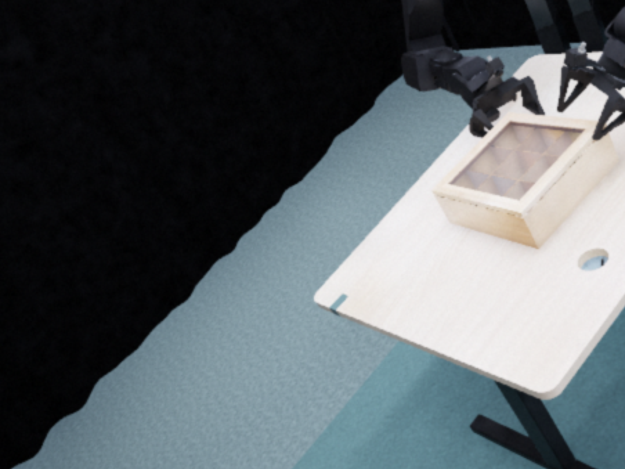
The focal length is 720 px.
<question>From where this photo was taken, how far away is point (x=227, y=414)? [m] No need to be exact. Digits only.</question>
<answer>2.4</answer>
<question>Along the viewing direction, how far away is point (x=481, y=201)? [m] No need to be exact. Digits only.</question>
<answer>1.3</answer>
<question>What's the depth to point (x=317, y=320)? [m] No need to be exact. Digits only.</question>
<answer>2.5</answer>
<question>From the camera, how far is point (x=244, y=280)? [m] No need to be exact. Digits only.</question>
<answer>3.0</answer>
